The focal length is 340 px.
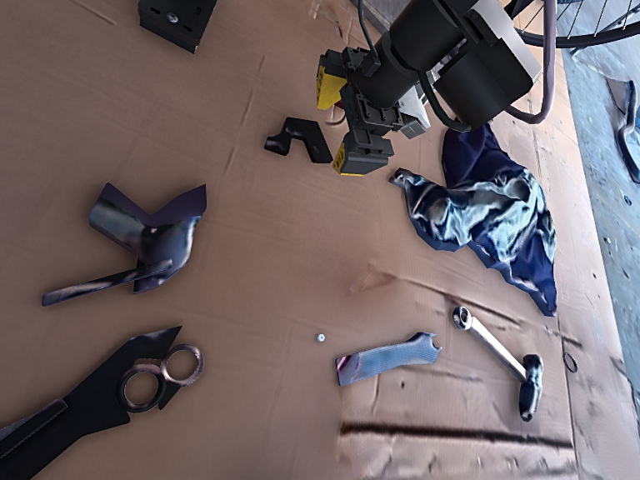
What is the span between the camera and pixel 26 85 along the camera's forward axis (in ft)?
1.04

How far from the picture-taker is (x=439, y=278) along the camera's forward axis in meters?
0.52

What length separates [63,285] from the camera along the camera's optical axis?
0.29 metres

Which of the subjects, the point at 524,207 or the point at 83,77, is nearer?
the point at 83,77

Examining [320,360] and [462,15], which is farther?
[320,360]

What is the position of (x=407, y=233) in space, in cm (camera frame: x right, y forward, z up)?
(13.3, 51.7, 1.0)

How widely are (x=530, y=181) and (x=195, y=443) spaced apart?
2.208 feet

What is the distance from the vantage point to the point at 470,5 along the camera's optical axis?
250 millimetres

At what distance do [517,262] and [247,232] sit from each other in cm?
48.4

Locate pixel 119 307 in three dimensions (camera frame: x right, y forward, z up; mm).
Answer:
(-178, 301, -60)

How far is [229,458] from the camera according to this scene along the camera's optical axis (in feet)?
1.01

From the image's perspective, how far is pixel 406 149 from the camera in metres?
0.58

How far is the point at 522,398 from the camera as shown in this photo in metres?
0.51

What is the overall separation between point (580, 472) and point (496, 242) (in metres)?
0.39

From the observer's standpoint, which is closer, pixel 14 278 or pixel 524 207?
pixel 14 278

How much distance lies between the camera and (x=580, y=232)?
829 millimetres

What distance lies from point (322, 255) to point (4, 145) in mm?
323
